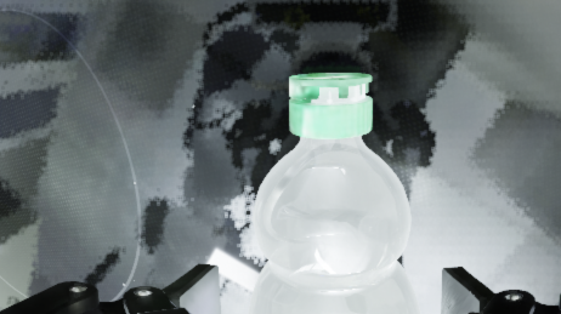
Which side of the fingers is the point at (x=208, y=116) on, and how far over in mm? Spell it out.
fifty-six millimetres to the left

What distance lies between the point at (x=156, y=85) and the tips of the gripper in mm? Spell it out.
one hundred eighteen millimetres

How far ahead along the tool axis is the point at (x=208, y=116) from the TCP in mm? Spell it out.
nineteen millimetres

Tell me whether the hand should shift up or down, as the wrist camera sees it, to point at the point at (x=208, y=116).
up

